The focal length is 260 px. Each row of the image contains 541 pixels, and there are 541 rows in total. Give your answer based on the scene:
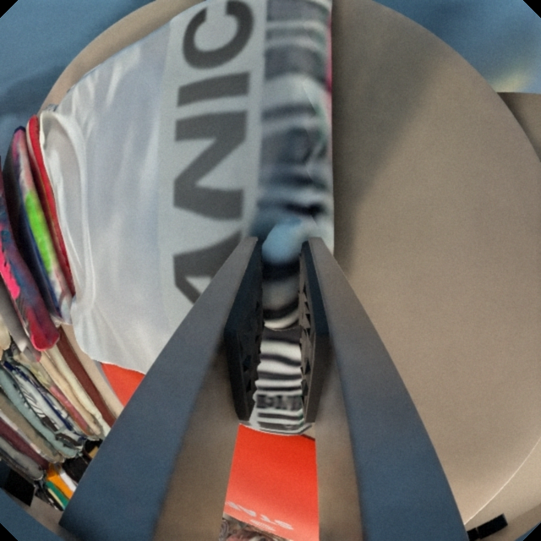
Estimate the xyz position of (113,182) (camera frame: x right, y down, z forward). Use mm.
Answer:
(-76, -43, 103)

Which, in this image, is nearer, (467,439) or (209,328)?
(209,328)

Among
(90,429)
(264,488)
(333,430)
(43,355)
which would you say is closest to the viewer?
(333,430)

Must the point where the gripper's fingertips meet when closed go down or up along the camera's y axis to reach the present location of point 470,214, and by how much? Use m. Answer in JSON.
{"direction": "up", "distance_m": 0.021}

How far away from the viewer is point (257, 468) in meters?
0.20

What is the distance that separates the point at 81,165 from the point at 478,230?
0.20 m

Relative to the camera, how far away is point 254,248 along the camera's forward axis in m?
0.07

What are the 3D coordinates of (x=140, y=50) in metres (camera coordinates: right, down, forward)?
(-0.061, -0.103, 0.076)

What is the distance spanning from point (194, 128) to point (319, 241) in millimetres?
58

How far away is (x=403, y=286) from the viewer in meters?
0.09

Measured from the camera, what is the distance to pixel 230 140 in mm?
71

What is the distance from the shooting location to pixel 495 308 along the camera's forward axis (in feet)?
0.23

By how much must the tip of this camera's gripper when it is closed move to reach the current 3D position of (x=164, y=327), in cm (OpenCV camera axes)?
(-5.4, 2.5, 3.3)

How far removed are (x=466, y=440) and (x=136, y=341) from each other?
0.22 metres

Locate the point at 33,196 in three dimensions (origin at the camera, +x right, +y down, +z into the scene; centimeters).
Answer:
(-24.7, -7.7, 17.6)

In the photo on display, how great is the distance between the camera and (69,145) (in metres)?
0.12

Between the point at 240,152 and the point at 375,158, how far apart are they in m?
0.04

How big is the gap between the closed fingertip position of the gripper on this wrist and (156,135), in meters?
0.07

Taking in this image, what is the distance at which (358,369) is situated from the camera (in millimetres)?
26

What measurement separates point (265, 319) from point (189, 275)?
0.116 feet

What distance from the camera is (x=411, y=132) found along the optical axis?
0.07 meters

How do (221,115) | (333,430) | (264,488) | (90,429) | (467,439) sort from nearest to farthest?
(333,430), (221,115), (467,439), (264,488), (90,429)

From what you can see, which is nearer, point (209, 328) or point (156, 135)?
point (209, 328)

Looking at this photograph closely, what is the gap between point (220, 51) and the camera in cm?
6.3

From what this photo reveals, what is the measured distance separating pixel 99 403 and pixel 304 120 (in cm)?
61.0

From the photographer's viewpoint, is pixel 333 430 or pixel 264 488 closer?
pixel 333 430

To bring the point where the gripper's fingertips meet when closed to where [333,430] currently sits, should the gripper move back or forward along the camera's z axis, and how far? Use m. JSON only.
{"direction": "back", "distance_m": 0.053}
